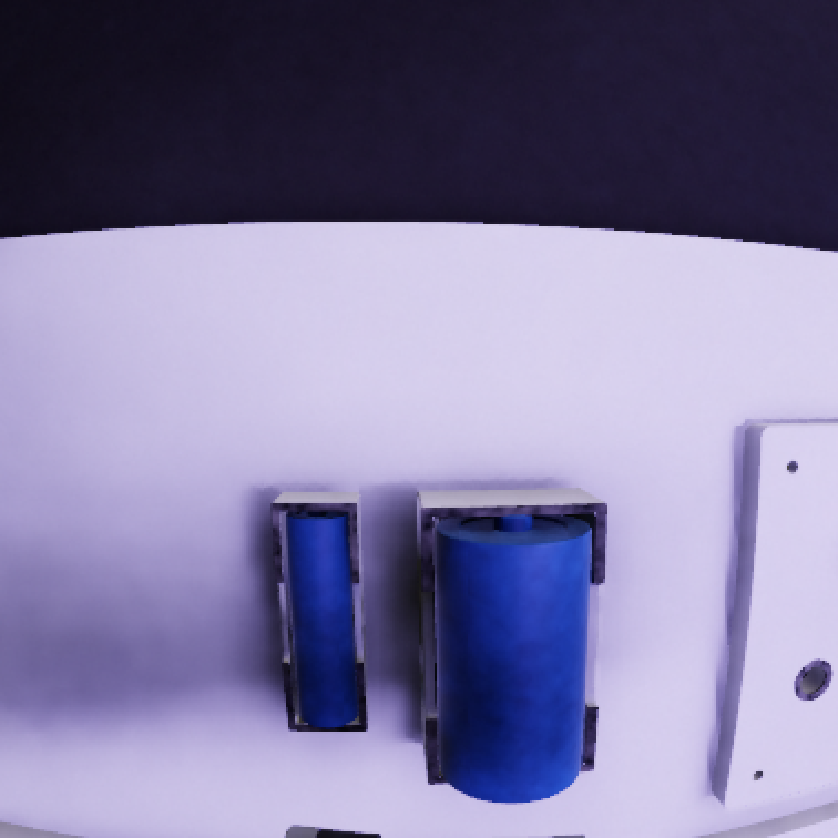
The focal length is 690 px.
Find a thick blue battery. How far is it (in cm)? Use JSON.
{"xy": [524, 612], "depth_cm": 12.8}
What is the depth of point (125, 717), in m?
0.149
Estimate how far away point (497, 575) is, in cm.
12.8
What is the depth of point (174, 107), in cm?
15.0
